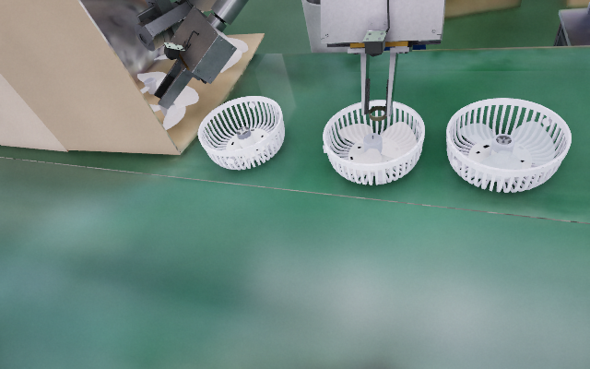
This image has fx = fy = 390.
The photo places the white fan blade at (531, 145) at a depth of 22 inches.
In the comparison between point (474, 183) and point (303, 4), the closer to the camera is point (474, 183).
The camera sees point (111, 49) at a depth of 24 inches.
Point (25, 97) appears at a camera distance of 30 inches.
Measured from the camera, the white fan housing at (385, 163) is 22 inches away.
